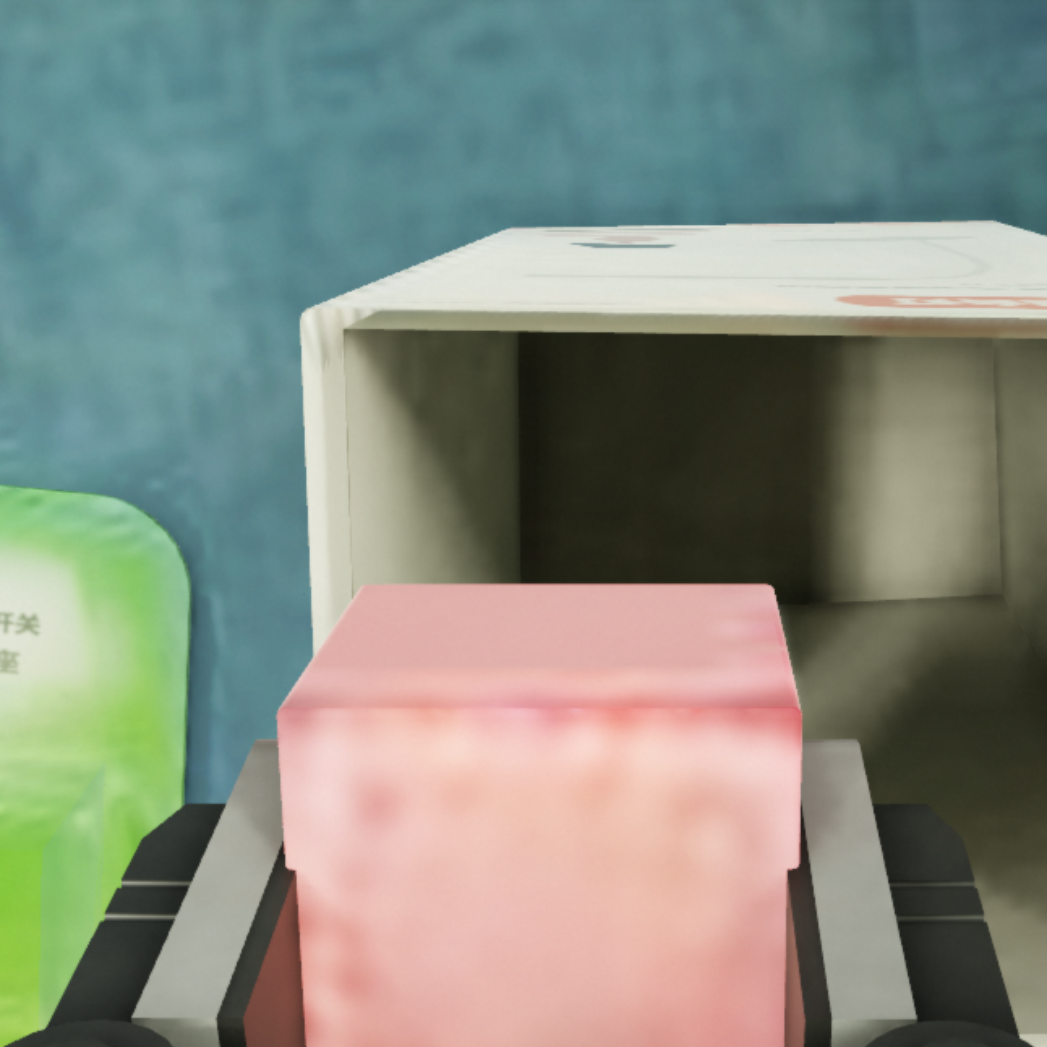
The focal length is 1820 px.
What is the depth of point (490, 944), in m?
0.12
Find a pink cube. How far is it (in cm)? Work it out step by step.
Position in the image: (582, 846)
Edges: (296, 890), (785, 890)
Size in the image = 785 - 296 = 489 px
Actual size ≈ 3.3 cm
Depth = focal length · actual size / size in the image = 1820 · 3.3 / 489 = 12.3 cm
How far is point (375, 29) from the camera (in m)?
0.36
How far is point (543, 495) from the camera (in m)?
0.38
